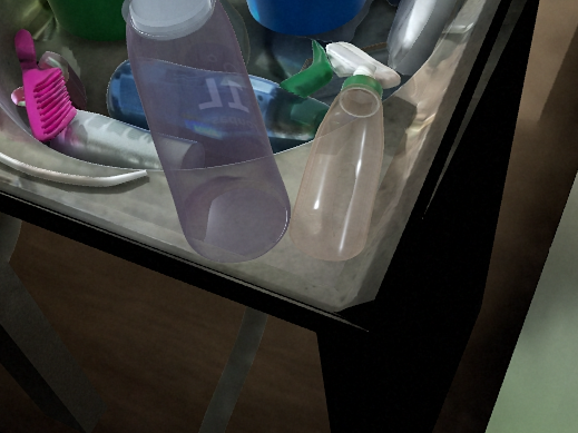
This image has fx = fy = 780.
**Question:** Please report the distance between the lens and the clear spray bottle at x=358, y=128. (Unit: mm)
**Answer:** 627 millimeters

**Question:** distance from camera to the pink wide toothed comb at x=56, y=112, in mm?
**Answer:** 781 millimeters

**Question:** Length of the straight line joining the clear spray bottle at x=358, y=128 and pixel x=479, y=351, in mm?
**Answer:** 925 millimeters

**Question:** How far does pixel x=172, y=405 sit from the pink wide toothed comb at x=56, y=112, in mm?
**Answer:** 797 millimeters

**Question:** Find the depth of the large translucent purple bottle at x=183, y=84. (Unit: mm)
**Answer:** 484 millimeters

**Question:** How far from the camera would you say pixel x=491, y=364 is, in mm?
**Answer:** 1423 millimeters

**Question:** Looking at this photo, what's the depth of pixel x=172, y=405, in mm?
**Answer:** 1439 millimeters

